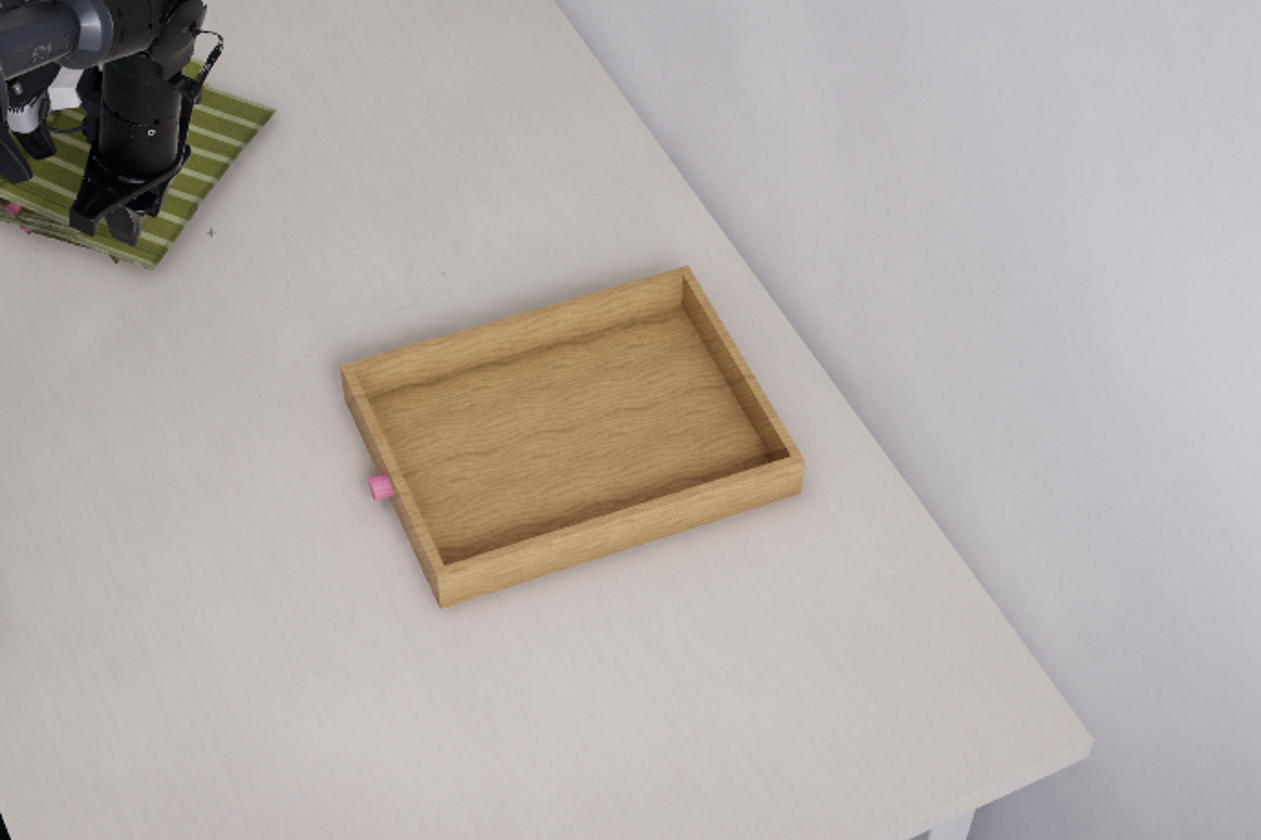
distance from camera to the box at (623, 449): 1.66 m.
the box at (623, 449) est. width: 0.31 m.
